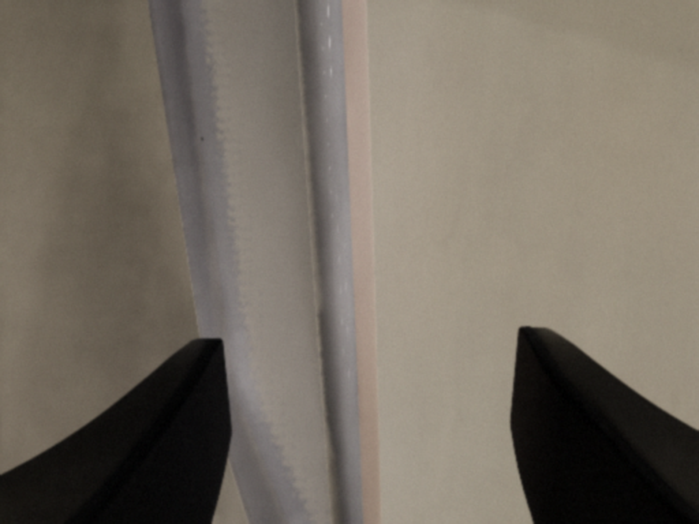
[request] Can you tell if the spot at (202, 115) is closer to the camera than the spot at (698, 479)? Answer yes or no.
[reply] no
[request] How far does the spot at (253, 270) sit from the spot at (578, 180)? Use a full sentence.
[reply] A straight line from the spot at (578, 180) to the spot at (253, 270) would be 9.7 inches long.
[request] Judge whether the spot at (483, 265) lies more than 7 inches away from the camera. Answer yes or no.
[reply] yes
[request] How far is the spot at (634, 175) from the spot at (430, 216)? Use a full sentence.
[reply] A string stretched from the spot at (634, 175) to the spot at (430, 216) would measure 5.0 inches.
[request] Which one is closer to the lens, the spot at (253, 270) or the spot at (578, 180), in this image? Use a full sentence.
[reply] Weighing the spot at (253, 270) against the spot at (578, 180) for camera distance, the nearer is the spot at (253, 270).
